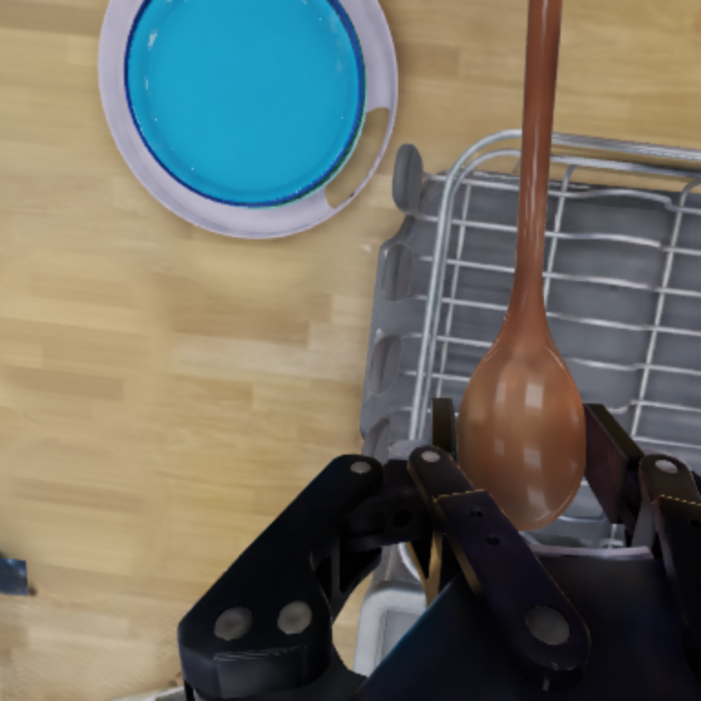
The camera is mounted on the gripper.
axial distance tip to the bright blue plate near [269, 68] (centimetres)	26
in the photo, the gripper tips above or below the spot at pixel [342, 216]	below
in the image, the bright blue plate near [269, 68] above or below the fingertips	above
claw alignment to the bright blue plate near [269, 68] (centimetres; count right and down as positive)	[-15, -17]
